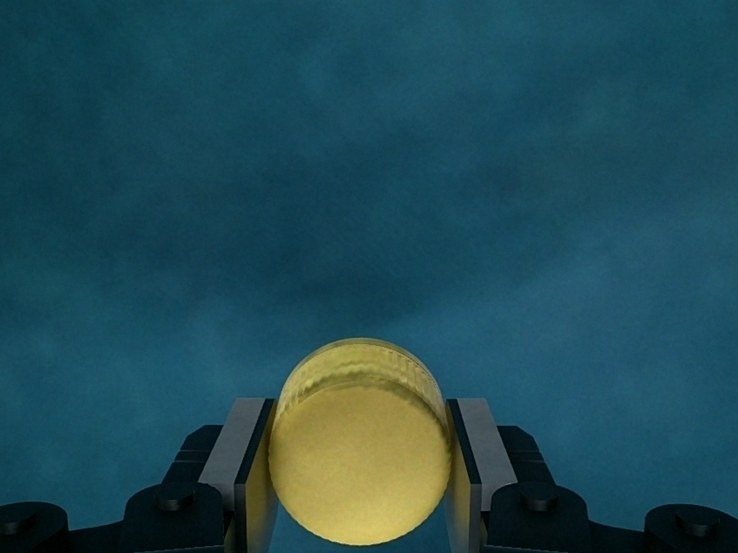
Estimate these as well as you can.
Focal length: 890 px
what depth is point (541, 146) at
I need it in cm. Round it. Tell me briefly.
Answer:
About 19 cm from the camera.
Between point (231, 289) and point (541, 146), how far is it in cm? Round it. Tell me briefly.
Answer:
That's roughly 8 cm.
Is it more than 8 cm from the camera to point (30, 180)? Yes or no?
Answer:
Yes
Between point (712, 111) and point (707, 389), how far is it in cm? Round it. Tell me briefly.
Answer:
6 cm or so.
Tell me the distance from the camera to point (231, 289). I need it in cm. Round it. Tell me briefly.
Answer:
Depth: 21 cm.
What's the z-distance of point (712, 111) from the camera in cm? Round it. Tell me briefly.
Answer:
Somewhere near 18 cm.
Taking 10 cm as the threshold, is point (707, 389) beyond it from the camera? Yes or no?
Answer:
Yes
